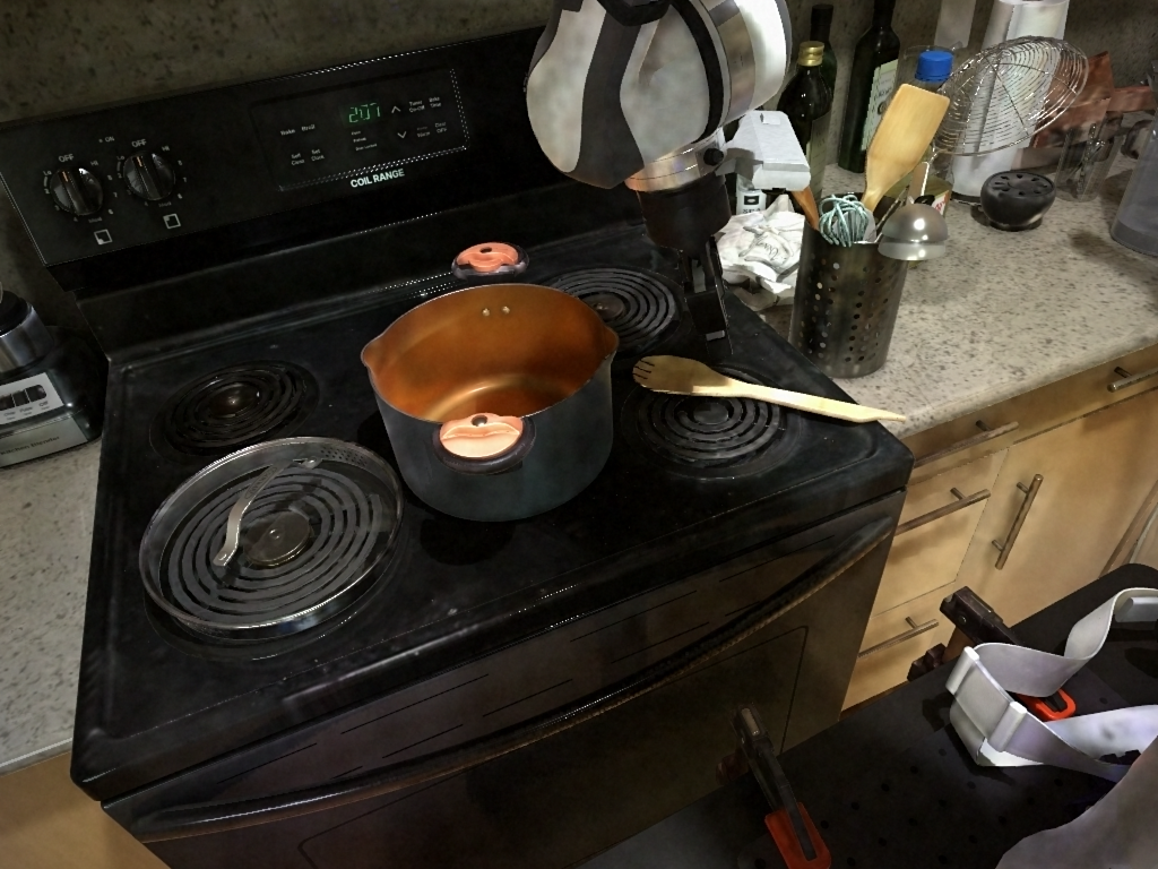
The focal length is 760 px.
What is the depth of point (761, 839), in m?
0.497
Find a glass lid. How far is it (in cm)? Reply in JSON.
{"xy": [334, 513], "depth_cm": 67.6}
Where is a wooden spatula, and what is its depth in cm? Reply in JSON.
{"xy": [889, 153], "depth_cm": 82.1}
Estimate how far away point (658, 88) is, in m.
0.464
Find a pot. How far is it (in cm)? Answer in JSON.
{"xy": [513, 420], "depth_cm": 59.7}
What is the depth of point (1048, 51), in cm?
105.1
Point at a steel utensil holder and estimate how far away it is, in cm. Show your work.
Position in the image: (840, 321)
Endpoints: (795, 290), (896, 315)
Size in the image = sqrt((896 - 795)^2 + (315 - 290)^2) = 104 px
True size: about 11.6 cm
Depth = focal length * true size / size in the image = 760 * 11.6 / 104 = 84.8 cm
